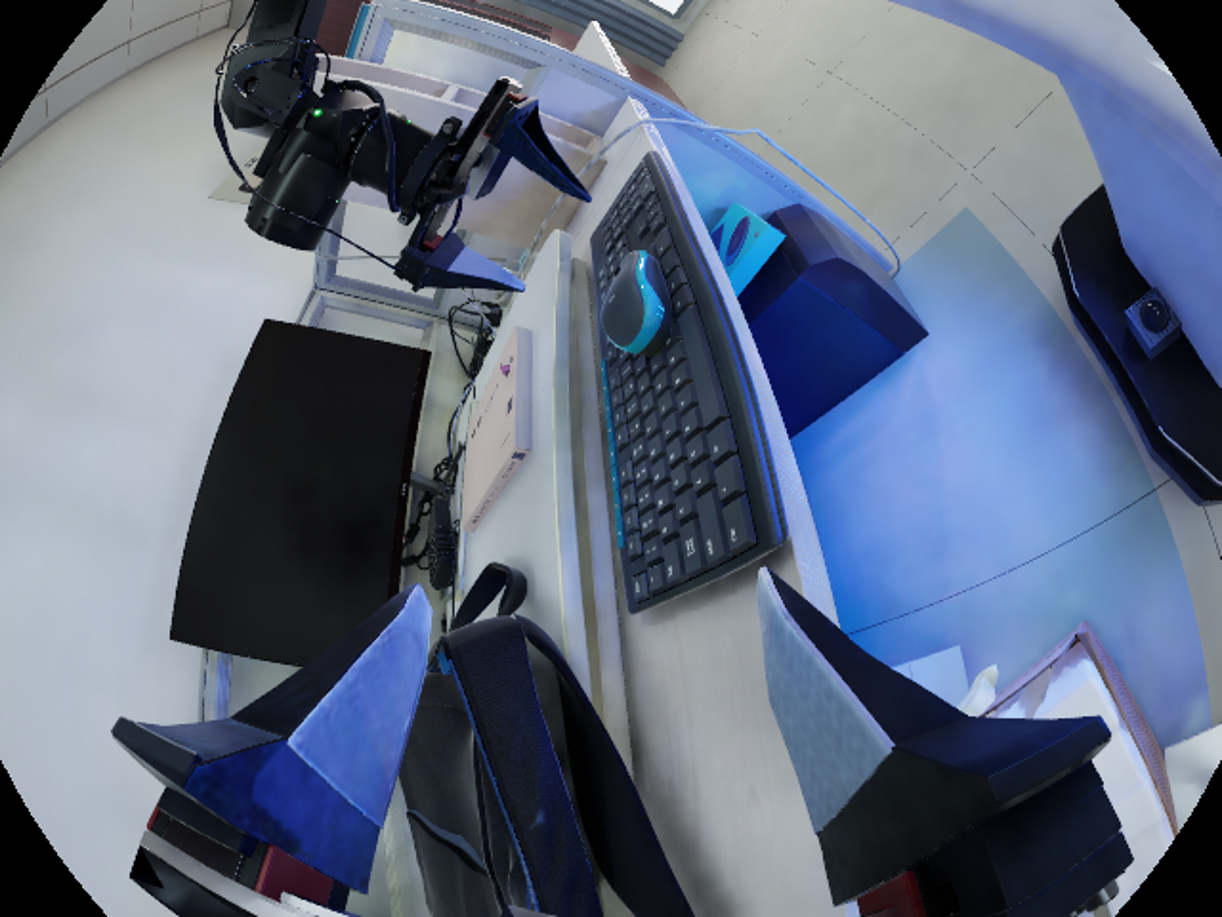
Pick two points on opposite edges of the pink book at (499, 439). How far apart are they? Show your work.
True span ≈ 19.2 cm
Endpoints: (493, 504), (510, 334)
Span in pixels = √((510 − 493)² + (504 − 334)²) = 171 px
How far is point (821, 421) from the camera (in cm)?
109.2
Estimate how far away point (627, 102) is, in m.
0.60
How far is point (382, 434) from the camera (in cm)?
66.9
